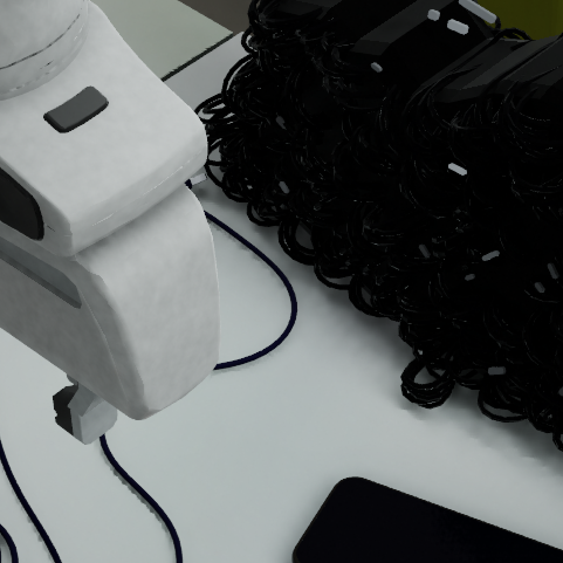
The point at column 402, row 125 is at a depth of 1.12 m.
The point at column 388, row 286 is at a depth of 1.21 m.
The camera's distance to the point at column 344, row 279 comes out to 1.26 m.
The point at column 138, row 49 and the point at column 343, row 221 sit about 0.27 m from each other.
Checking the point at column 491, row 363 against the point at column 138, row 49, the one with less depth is the point at column 491, row 363.
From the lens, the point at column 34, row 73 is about 0.66 m away.
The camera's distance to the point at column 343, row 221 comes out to 1.23 m.
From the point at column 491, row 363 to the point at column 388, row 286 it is 0.09 m.
